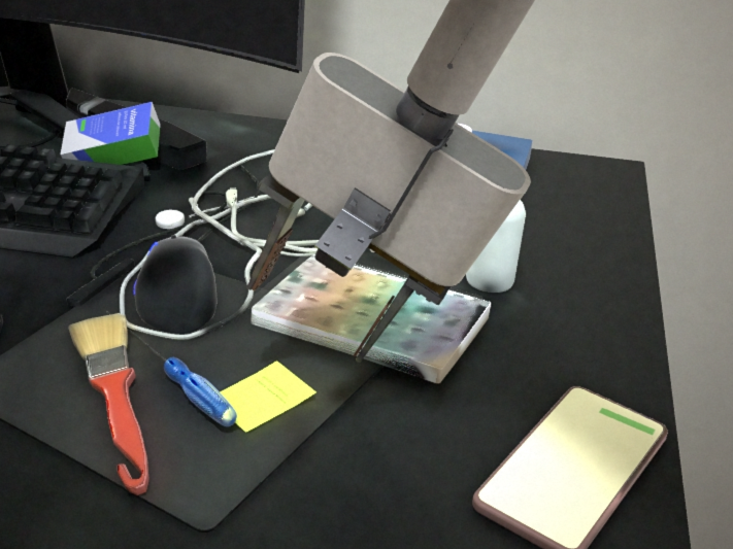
[INFO] distance camera to the small box seen at <130, 124>: 39.0 inches.
[INFO] estimated depth of the smartphone seen at <541, 498>: 24.7 inches.
[INFO] camera depth of the spot at pixel <305, 503>: 24.5 inches.
